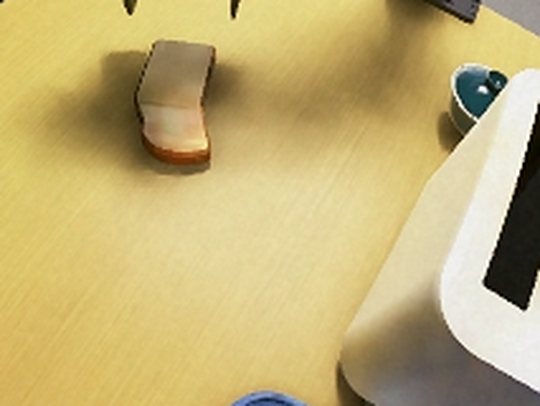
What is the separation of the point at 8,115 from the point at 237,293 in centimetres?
28.4

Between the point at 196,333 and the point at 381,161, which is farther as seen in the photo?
the point at 381,161

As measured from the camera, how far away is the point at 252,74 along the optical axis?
0.466m

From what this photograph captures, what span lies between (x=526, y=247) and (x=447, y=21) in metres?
0.422

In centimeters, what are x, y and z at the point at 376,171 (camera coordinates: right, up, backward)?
(9.9, 2.9, -42.8)

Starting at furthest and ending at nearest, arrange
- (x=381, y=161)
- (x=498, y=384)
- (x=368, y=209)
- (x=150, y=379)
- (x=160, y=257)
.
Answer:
(x=381, y=161), (x=368, y=209), (x=160, y=257), (x=150, y=379), (x=498, y=384)

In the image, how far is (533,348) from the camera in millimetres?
186

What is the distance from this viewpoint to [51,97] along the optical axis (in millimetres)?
426

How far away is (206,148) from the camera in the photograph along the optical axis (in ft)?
1.294

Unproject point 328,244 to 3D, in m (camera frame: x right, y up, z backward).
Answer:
(0.048, -0.035, -0.387)

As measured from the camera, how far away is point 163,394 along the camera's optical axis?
12.45 inches

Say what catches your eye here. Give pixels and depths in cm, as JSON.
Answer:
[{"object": "white toaster", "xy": [488, 331], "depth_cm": 18.8}]

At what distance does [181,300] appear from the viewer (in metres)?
0.351

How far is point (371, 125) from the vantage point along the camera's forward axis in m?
0.453

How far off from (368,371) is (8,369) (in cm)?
26.3

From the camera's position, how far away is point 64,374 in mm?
312

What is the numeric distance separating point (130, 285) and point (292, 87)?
0.825 feet
